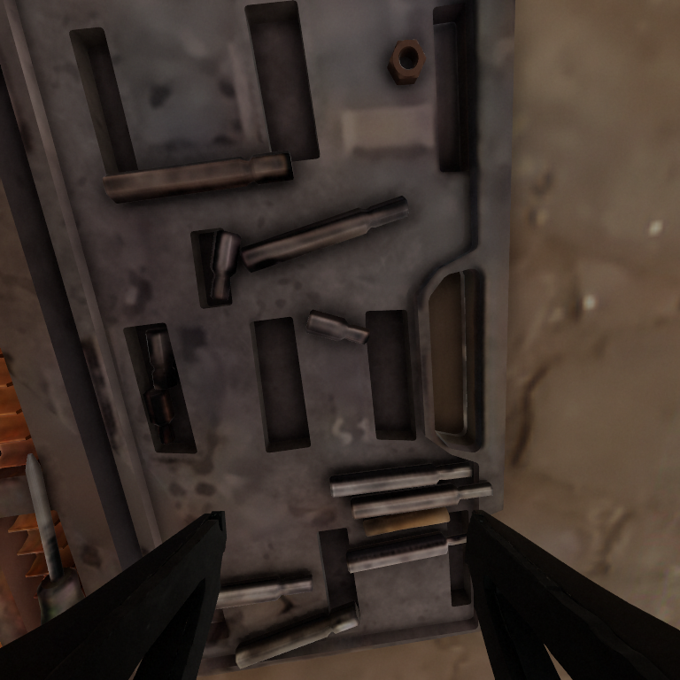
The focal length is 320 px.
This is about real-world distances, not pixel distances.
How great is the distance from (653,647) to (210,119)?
0.596ft

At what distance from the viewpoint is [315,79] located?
130 millimetres

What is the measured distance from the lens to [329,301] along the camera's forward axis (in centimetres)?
15.0

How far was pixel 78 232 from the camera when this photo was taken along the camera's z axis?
13.6 cm

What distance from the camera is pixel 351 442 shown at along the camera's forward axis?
0.167 meters

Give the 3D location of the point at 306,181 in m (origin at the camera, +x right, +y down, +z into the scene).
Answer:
(-0.014, -0.068, 0.138)

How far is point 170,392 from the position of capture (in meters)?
0.165

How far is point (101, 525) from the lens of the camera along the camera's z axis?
0.152 m

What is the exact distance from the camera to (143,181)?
0.409 feet

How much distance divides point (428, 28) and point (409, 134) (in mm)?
39

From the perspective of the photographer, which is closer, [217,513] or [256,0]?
[217,513]

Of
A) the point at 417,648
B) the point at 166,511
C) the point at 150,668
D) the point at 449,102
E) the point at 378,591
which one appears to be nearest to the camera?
the point at 150,668

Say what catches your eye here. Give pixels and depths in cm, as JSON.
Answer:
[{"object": "green-handled screwdriver", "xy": [60, 583], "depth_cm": 15.1}]

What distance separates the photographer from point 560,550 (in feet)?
0.689

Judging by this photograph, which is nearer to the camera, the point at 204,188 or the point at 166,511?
the point at 204,188

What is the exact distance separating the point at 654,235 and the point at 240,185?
0.210 m

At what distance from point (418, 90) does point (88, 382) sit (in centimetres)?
19.6

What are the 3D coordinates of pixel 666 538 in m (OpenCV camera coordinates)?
(0.219, 0.133, 0.214)
